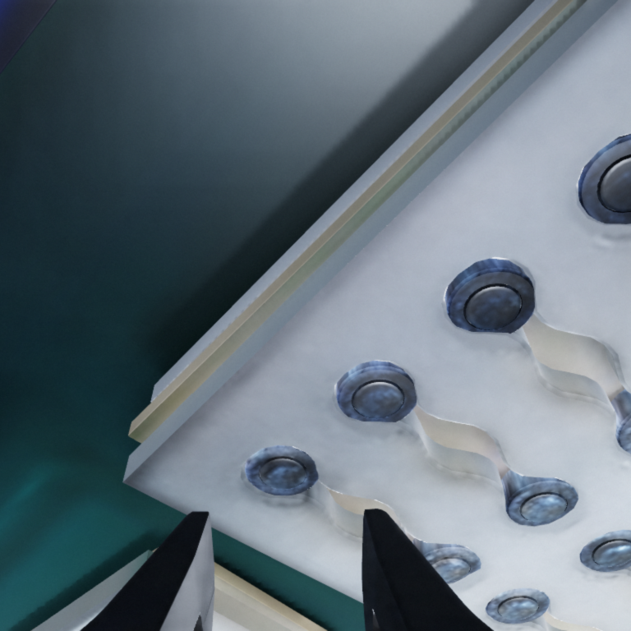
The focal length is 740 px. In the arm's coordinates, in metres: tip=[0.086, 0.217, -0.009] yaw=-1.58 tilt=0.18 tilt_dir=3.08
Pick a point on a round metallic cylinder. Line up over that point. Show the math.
Round metallic cylinder: at (515, 606)
Where the gripper would land: (288, 487)
Offset right in the image: about 0.043 m
Offset up in the image: about -0.035 m
Image right, in the arm's axes = (cos(yaw), sin(yaw)) = (cos(-1.58), sin(-1.58)) = (-0.009, -1.000)
Image up, in the arm's axes = (-sin(yaw), cos(yaw)) = (1.000, -0.009)
Move = offset right * image right + offset up * image up = 0.043 * (-0.009, -1.000) + (-0.035) * (1.000, -0.009) = (-0.035, -0.043) m
Target = tip + move = (0.086, 0.217) + (-0.035, -0.043) = (0.051, 0.174) m
Distance to move = sqrt((-0.035)^2 + (-0.043)^2) = 0.055 m
Lined up to begin with (within 0.02 m)? 0.055 >= 0.02, so no
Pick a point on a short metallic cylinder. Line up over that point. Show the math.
Short metallic cylinder: at (287, 479)
Where the gripper would land: (288, 487)
Offset right in the image: about 0.000 m
Offset up in the image: about 0.002 m
Image right, in the arm's axes = (cos(yaw), sin(yaw)) = (cos(-1.58), sin(-1.58)) = (-0.009, -1.000)
Image up, in the arm's axes = (-sin(yaw), cos(yaw)) = (1.000, -0.009)
Move = offset right * image right + offset up * image up = 0.000 * (-0.009, -1.000) + 0.002 * (1.000, -0.009) = (0.002, 0.000) m
Target = tip + move = (0.086, 0.217) + (0.002, 0.000) = (0.088, 0.217) m
Distance to move = sqrt(0.002^2 + 0.000^2) = 0.002 m
Lined up to begin with (within 0.02 m)? 0.002 < 0.02, so yes
